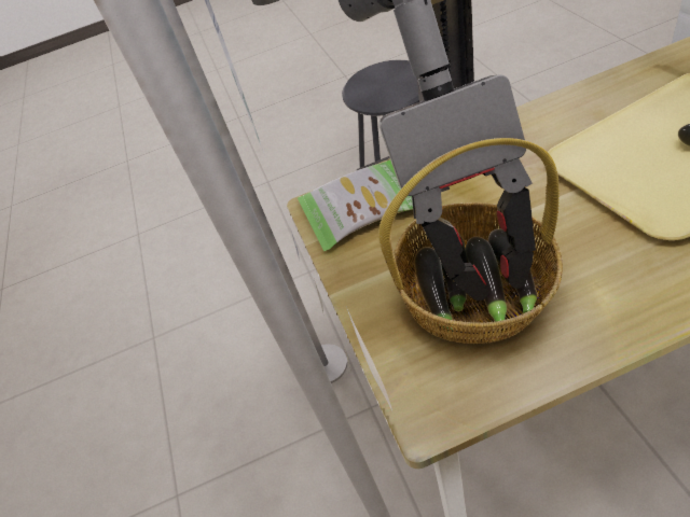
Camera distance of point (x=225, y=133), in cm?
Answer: Approximately 108cm
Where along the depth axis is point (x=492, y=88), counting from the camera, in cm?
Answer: Approximately 72cm
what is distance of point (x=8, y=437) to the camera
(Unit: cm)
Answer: Approximately 180cm
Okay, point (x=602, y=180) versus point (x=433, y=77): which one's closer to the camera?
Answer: Point (x=433, y=77)
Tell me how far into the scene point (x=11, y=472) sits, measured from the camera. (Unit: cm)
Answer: Approximately 171cm
